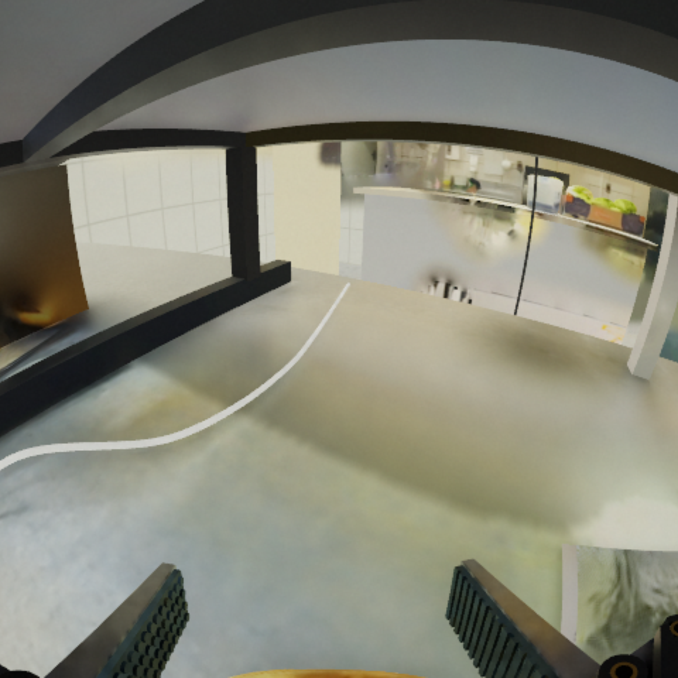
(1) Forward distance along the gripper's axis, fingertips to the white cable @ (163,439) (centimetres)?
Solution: Roughly 8.1 cm ahead of the tips.
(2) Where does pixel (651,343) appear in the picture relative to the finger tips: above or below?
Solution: Pixel (651,343) appears above the finger tips in the picture.
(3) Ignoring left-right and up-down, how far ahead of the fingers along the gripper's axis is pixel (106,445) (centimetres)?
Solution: Still 6.1 cm.
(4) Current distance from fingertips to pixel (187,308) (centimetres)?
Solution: 28.8 cm away.
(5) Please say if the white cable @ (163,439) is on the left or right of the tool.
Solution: Left, judging by the image.
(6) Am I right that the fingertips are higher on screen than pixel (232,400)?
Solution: No.
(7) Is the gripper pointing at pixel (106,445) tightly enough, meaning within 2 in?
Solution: No
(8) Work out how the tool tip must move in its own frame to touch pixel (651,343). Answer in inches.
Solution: It's 13.8 in right, 3.6 in up and 4.9 in forward in the gripper's frame.
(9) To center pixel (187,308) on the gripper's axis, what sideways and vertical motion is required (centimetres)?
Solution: The alignment correction needed for pixel (187,308) in the gripper's own frame is 12.5 cm left and 13.7 cm up.
